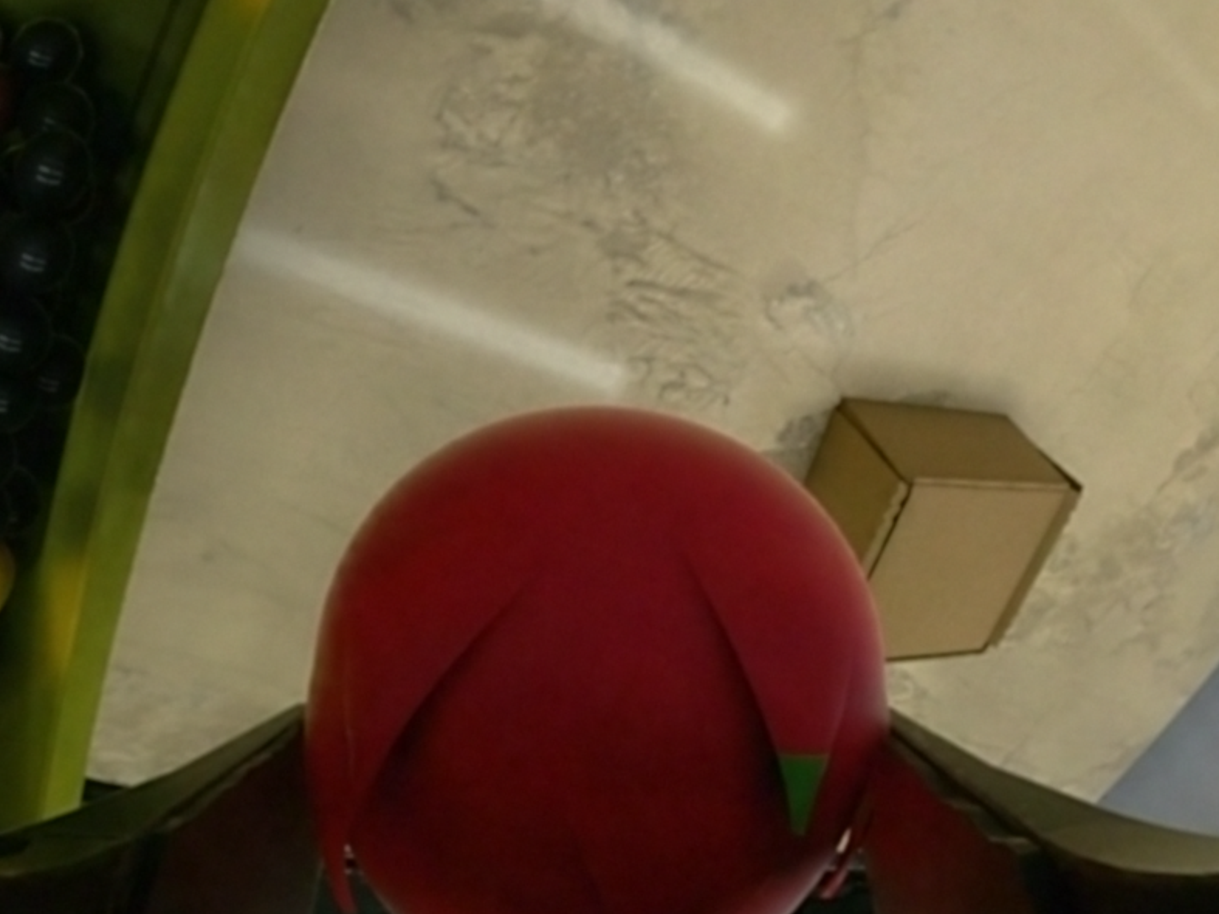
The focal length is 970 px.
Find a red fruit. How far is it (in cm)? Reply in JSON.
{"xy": [564, 699], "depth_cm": 10.2}
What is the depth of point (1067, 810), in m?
0.09
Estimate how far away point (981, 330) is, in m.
0.43
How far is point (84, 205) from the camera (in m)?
0.24
